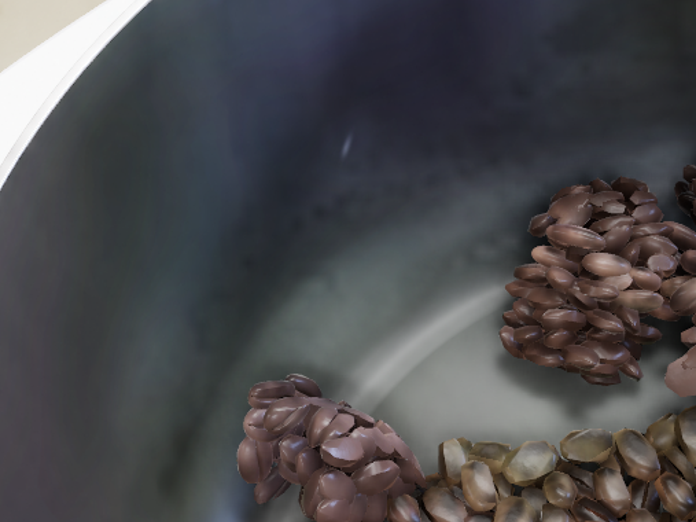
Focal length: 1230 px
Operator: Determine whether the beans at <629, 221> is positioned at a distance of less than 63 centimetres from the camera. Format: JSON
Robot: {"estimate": true}
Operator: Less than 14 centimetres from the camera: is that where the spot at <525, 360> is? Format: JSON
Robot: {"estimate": false}
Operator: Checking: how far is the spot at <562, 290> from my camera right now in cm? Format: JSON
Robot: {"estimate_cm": 25.7}
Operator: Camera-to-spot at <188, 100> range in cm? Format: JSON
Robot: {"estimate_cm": 21.1}
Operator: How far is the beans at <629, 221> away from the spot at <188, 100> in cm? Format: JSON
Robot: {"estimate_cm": 10.2}
